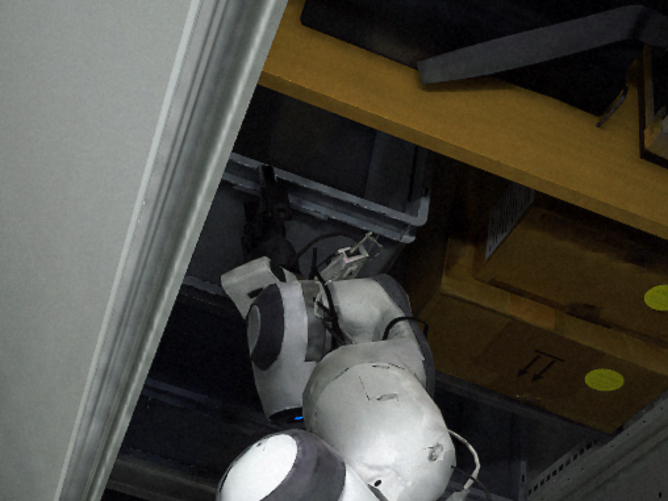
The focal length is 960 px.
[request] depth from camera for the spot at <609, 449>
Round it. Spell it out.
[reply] one hundred sixty-eight centimetres
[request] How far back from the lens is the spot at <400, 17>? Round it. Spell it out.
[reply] one hundred twenty-one centimetres
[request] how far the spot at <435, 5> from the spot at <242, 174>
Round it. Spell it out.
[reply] thirty-four centimetres
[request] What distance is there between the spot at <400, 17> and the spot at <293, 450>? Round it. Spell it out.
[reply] sixty-nine centimetres
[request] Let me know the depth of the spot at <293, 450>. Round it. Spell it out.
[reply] sixty-nine centimetres
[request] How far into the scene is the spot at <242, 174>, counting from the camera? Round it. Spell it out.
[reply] one hundred thirty-three centimetres
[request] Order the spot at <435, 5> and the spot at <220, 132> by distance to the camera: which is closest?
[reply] the spot at <220, 132>
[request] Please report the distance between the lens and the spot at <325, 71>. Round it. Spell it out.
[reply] one hundred eighteen centimetres
